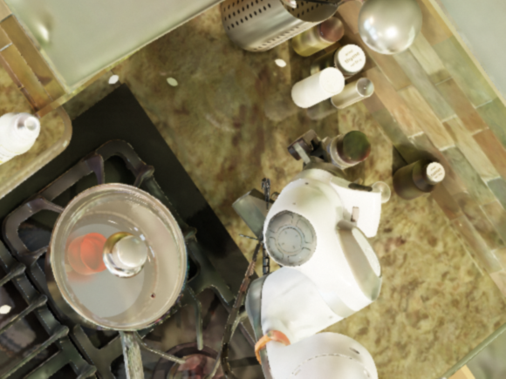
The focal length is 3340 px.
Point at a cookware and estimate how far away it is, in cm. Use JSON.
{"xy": [113, 247], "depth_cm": 428.8}
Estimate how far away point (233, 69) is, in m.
4.611
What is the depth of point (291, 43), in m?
4.652
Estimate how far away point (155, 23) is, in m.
3.922
